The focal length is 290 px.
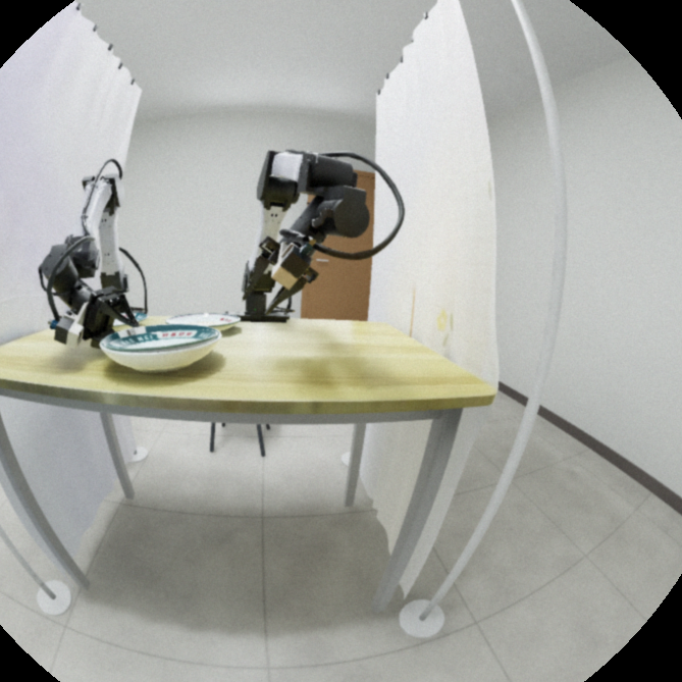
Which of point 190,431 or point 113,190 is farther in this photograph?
point 190,431

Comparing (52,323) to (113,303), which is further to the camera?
(113,303)

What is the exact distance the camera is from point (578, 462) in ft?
4.250

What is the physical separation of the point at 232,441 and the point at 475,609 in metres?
1.350

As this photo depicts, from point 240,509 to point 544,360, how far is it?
43.81 inches

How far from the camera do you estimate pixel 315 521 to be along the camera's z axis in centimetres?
96.4

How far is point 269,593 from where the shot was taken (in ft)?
2.049

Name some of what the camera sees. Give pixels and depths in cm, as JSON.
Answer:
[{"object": "green rimmed plate", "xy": [170, 341], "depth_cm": 46.0}]

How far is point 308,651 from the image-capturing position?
448 millimetres

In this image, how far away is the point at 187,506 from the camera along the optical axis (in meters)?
0.915

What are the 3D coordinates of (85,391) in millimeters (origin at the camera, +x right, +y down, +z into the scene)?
(-331, 65, 274)

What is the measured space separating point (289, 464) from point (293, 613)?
0.767 metres

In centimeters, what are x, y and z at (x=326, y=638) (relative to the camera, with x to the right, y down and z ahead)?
(-2.0, 79.8, 49.6)

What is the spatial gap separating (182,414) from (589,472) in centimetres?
201.4

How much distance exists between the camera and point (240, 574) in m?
0.674

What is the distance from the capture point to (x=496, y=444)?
5.111ft

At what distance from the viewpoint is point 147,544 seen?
0.676m

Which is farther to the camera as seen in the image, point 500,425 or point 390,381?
point 500,425
